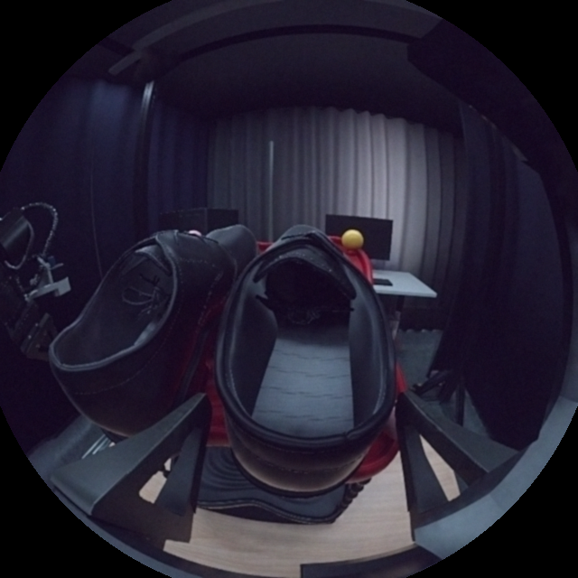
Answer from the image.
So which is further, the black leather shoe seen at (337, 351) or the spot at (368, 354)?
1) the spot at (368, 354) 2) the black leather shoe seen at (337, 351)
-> 2
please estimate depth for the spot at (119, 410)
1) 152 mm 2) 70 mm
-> 2
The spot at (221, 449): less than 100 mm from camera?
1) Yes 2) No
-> 2
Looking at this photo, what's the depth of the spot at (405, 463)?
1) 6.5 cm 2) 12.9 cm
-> 1
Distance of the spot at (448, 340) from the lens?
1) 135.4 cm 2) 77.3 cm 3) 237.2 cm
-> 1
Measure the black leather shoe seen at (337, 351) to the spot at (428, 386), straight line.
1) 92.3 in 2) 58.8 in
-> 2
